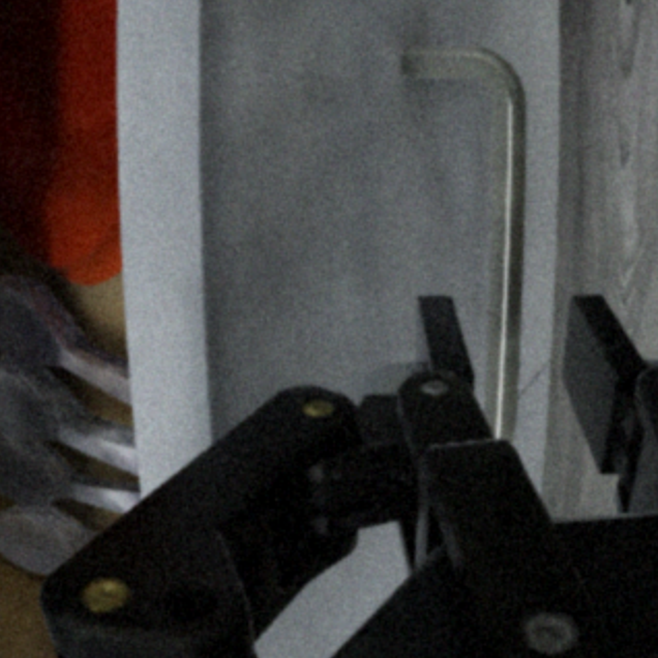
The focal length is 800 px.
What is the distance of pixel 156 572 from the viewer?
8.7 centimetres

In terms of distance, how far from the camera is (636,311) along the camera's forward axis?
2.872ft

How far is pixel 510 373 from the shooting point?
0.629ft

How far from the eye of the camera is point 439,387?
124 mm

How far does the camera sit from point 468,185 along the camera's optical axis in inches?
9.32

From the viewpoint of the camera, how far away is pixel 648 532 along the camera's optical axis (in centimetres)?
9.3

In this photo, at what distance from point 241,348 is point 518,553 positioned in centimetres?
7.3

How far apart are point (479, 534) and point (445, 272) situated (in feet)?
0.49

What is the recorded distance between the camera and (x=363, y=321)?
0.18m

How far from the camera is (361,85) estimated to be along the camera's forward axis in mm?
169

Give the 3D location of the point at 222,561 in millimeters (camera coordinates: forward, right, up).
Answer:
(89, -12, -27)

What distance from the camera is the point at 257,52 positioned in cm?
13.4

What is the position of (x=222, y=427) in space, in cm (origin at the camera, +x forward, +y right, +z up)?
(14.0, -1.9, -1.8)

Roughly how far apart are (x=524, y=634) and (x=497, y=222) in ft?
0.41

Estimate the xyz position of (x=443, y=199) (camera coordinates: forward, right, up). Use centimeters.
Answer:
(22.0, 3.2, 3.6)
